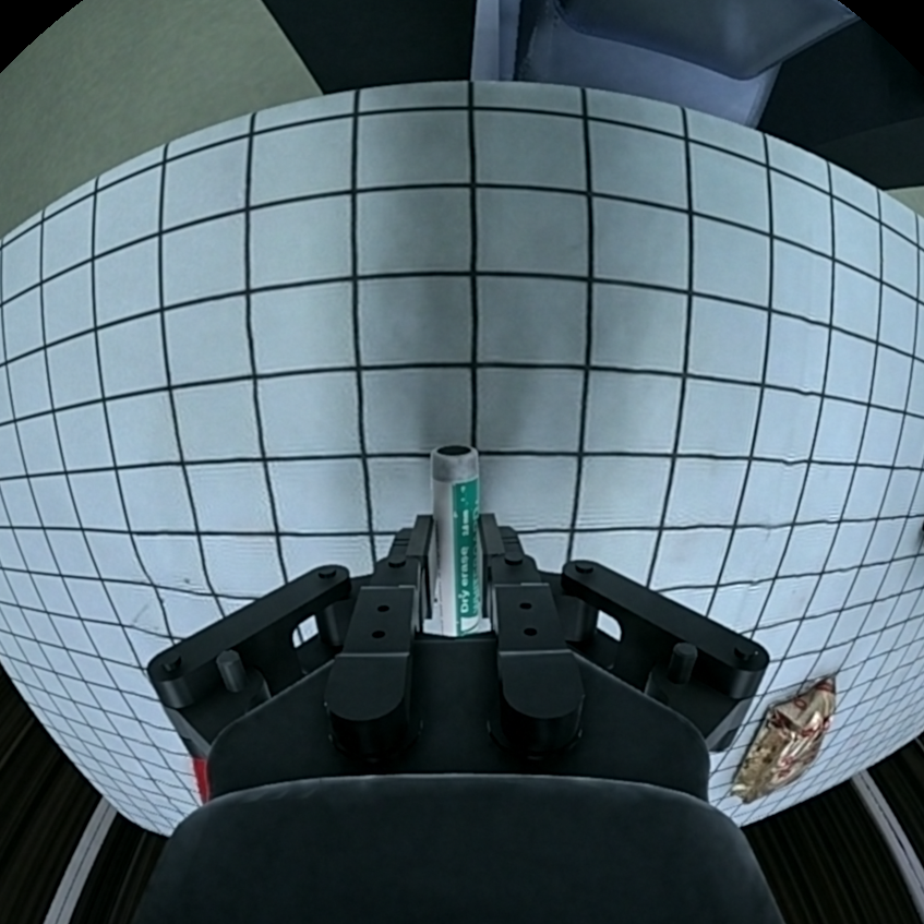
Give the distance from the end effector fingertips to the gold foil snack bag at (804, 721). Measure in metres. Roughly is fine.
0.35m.
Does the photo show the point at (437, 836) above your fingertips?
No.
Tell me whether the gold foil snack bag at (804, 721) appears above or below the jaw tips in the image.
Below.
